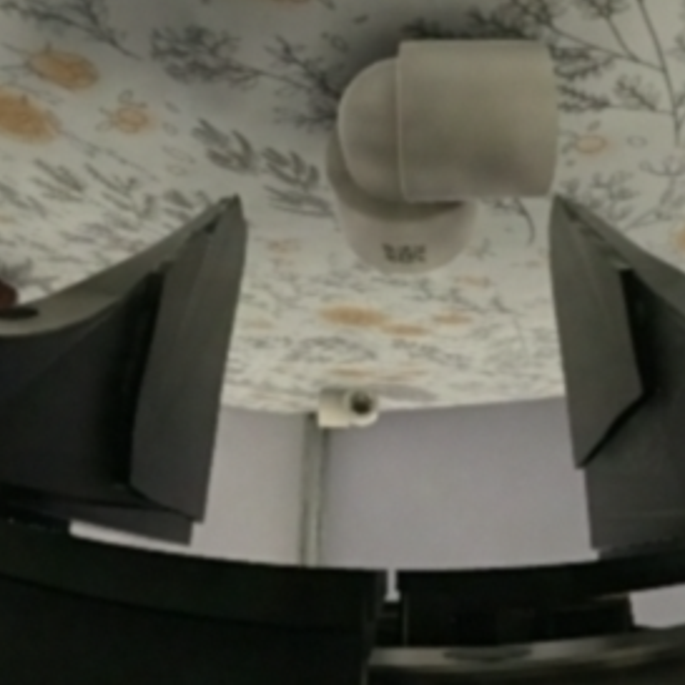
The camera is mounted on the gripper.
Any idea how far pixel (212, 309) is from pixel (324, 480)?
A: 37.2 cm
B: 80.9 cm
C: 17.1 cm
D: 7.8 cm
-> B
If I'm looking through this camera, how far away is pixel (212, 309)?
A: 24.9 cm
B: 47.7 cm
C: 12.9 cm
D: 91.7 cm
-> C
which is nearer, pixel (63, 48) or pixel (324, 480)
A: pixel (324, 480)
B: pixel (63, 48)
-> B
